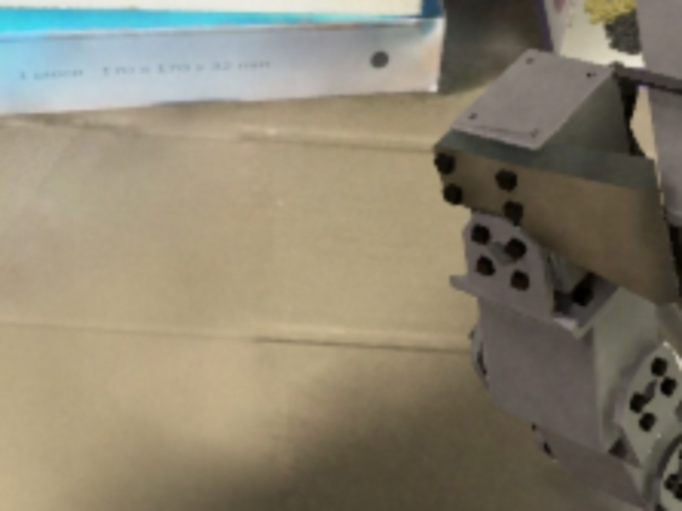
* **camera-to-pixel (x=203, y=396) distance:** 542 millimetres
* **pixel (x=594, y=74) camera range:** 393 millimetres
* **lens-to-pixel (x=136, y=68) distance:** 602 millimetres
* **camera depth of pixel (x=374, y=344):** 559 millimetres
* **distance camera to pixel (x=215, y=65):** 606 millimetres
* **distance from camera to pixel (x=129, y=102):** 611 millimetres
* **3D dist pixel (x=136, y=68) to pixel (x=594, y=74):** 235 millimetres
